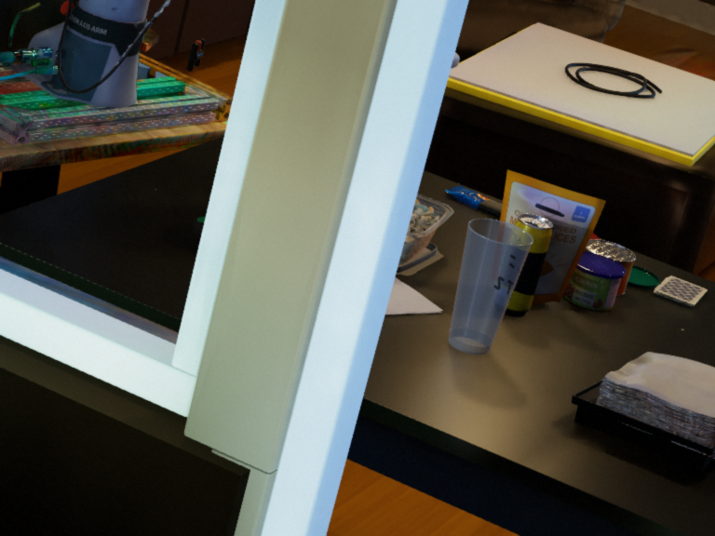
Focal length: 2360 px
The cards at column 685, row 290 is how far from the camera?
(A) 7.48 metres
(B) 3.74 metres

(B) 3.74 metres

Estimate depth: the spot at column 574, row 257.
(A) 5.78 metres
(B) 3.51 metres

(B) 3.51 metres

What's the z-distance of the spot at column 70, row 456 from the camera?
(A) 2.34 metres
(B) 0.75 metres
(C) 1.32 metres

(A) 2.34 metres

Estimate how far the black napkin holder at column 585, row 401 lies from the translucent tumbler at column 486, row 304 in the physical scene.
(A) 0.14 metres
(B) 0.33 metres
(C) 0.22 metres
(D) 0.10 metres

(C) 0.22 metres

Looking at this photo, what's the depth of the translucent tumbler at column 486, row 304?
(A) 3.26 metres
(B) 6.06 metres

(A) 3.26 metres

